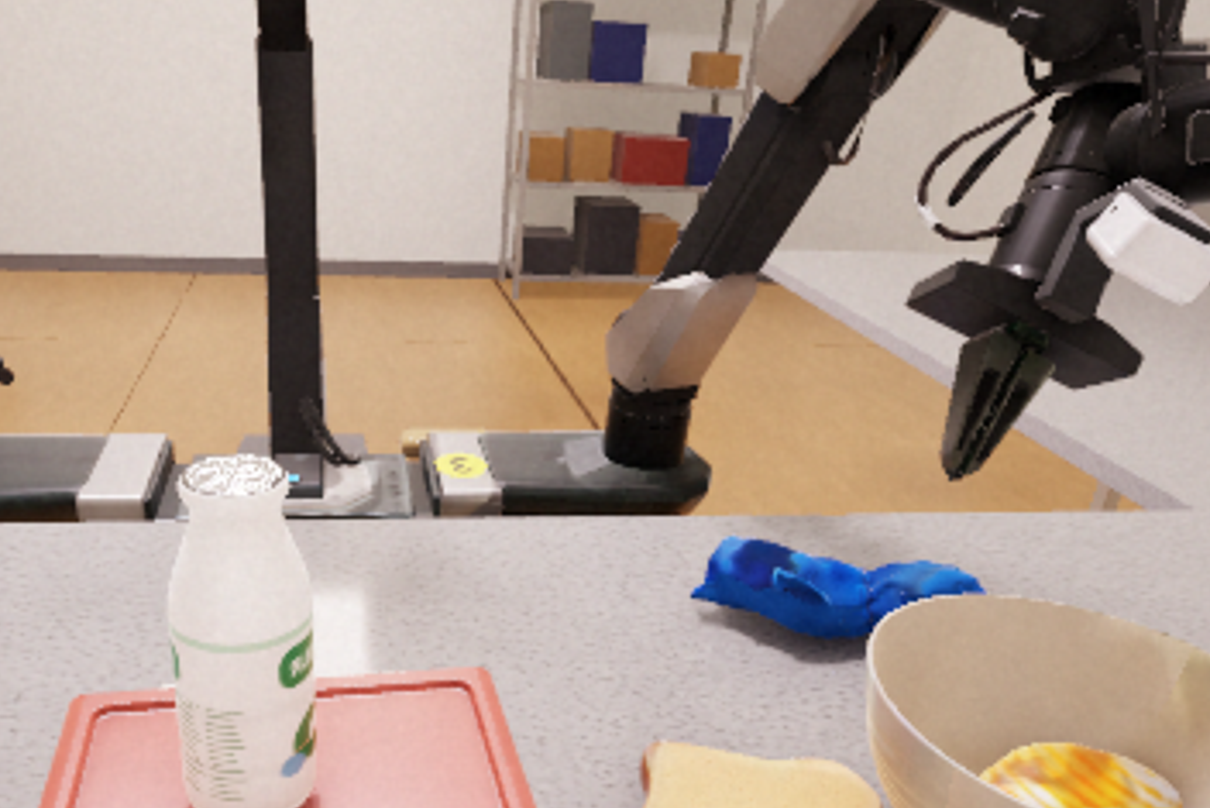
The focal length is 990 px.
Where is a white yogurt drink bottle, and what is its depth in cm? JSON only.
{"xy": [232, 606], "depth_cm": 33.3}
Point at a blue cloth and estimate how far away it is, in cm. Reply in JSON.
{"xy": [788, 586], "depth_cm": 64.8}
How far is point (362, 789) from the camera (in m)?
0.41
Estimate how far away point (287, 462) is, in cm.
93.3
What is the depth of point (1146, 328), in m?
1.55
